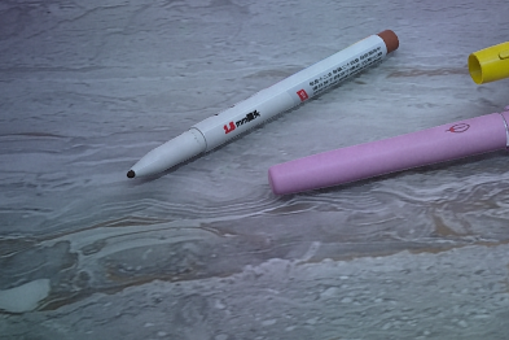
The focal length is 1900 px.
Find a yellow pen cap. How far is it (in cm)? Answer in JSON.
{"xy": [501, 59], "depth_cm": 62.5}
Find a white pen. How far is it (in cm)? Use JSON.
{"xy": [232, 126], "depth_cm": 65.1}
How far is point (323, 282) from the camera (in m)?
0.57
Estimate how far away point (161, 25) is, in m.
0.75
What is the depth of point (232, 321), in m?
0.55
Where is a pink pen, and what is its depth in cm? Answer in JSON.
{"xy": [490, 131], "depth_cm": 62.5}
